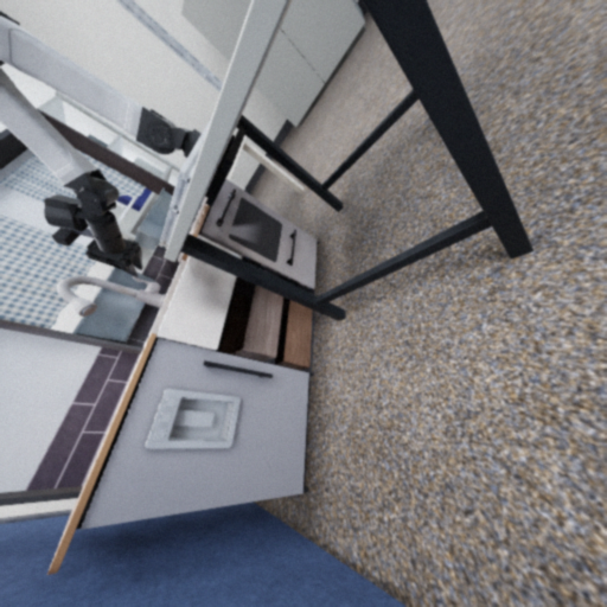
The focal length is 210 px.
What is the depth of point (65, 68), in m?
0.368
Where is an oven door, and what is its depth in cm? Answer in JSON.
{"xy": [260, 230], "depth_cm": 86.0}
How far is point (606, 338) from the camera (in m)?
0.321
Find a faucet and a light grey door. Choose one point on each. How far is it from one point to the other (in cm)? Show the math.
Faucet: at (87, 308), depth ≈ 54.4 cm
Light grey door: at (248, 423), depth ≈ 58.2 cm
Difference in the image plane ≈ 51.1 cm
Depth difference = 58.2 - 54.4 = 3.8 cm
Straight-line distance = sqrt(difference in the image plane^2 + depth difference^2) = sqrt(51.1^2 + 3.8^2) = 51.2 cm
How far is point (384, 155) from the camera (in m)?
0.927
